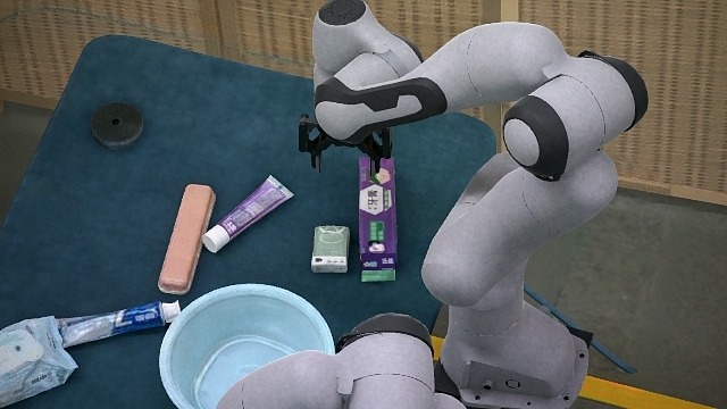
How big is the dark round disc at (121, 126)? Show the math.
Real span ~ 8.4 cm
Edges: (90, 126), (142, 126)
Span in pixels = 142 - 90 = 52 px
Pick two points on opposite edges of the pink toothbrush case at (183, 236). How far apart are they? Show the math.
Real span ~ 4.6 cm
Edges: (172, 233), (200, 241)
Span in pixels = sqrt((200 - 172)**2 + (241 - 233)**2) = 29 px
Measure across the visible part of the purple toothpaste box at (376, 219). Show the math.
Real span ~ 5.8 cm
Edges: (358, 219), (396, 219)
Span in pixels = 396 - 358 = 38 px
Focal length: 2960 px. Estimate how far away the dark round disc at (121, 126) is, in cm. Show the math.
Distance = focal length * real span / span in pixels = 2960 * 8.4 / 52 = 478.2 cm
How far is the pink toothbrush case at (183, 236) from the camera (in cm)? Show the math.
Distance = focal length * real span / span in pixels = 2960 * 4.6 / 29 = 469.5 cm
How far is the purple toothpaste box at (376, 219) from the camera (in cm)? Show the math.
Distance = focal length * real span / span in pixels = 2960 * 5.8 / 38 = 451.8 cm
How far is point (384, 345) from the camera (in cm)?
367.4
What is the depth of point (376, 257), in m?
4.58
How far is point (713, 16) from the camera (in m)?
5.08
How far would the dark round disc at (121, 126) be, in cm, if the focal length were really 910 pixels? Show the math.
Distance = focal length * real span / span in pixels = 910 * 8.4 / 52 = 147.0 cm
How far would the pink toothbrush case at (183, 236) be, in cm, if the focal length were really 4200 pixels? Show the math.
Distance = focal length * real span / span in pixels = 4200 * 4.6 / 29 = 666.2 cm
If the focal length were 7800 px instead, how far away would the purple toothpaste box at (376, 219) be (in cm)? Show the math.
Distance = focal length * real span / span in pixels = 7800 * 5.8 / 38 = 1190.5 cm
